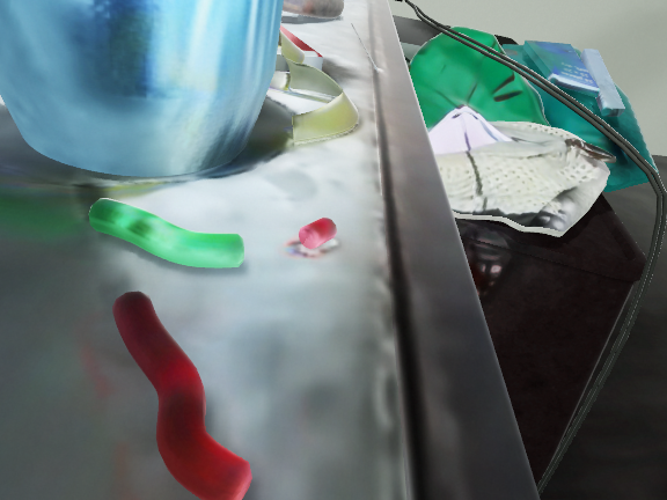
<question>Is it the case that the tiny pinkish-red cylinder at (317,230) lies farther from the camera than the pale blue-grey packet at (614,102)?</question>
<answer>no</answer>
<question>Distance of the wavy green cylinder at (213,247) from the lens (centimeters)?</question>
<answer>approximately 11.3 centimeters</answer>
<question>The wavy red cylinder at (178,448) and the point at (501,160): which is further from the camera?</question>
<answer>the point at (501,160)</answer>
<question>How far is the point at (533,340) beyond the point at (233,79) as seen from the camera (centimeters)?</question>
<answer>approximately 65.5 centimeters</answer>
